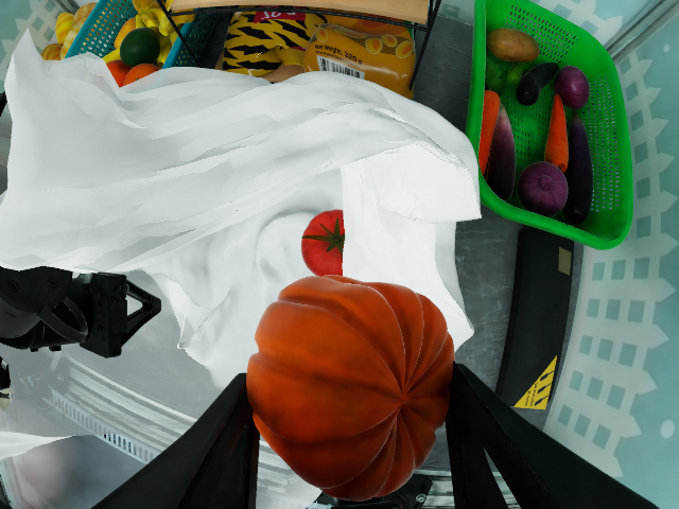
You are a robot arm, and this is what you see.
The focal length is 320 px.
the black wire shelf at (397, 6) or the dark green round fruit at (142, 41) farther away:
The dark green round fruit
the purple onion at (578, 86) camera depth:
0.34 metres
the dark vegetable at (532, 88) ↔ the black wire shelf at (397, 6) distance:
0.26 metres
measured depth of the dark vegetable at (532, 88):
0.36 metres
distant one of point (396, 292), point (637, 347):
Point (637, 347)
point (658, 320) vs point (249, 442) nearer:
Point (249, 442)
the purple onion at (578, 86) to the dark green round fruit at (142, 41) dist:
0.66 metres
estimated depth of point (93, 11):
0.32 metres
